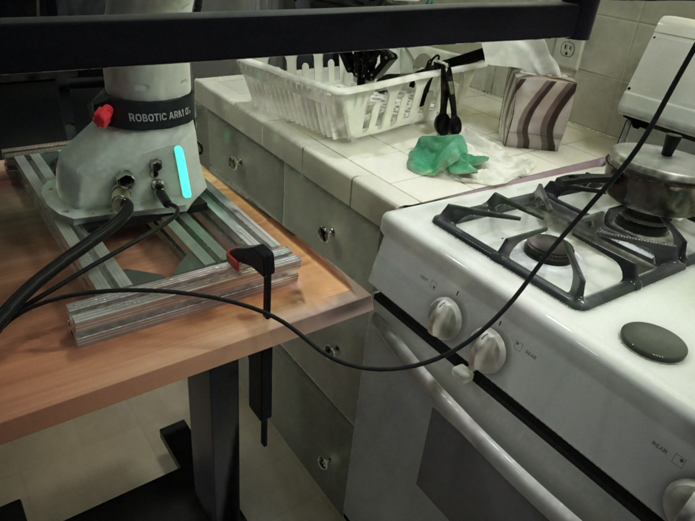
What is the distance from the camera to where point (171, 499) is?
1358mm

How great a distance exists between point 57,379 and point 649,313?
2.117ft

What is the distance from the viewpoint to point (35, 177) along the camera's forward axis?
89.0cm

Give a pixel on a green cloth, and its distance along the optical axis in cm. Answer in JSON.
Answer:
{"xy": [443, 156], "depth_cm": 99.8}

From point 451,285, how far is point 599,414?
0.773ft

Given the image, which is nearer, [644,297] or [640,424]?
[640,424]

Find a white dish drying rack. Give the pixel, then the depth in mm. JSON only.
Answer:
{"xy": [271, 89], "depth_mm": 1161}

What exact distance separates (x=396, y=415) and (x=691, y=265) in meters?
0.468

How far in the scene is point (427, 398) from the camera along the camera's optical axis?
2.789 feet

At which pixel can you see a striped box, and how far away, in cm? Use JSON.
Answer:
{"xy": [536, 120], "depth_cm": 112.0}

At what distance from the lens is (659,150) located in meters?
0.921

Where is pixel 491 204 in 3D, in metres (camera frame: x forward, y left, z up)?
(0.906, -0.216, 0.084)

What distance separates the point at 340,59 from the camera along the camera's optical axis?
1.399 metres

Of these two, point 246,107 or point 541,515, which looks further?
point 246,107

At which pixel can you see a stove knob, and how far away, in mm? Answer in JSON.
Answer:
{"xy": [447, 324], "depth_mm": 759}

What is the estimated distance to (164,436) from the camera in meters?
1.531

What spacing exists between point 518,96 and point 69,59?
962 millimetres

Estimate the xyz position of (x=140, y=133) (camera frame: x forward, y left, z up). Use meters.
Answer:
(0.779, 0.267, 0.165)

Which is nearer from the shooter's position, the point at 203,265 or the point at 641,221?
the point at 203,265

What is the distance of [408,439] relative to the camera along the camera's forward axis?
91.0cm

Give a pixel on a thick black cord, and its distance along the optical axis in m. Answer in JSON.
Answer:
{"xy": [45, 276], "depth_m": 0.638}

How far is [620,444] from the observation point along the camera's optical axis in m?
0.600

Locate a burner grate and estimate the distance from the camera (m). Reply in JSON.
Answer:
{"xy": [663, 257], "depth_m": 0.799}
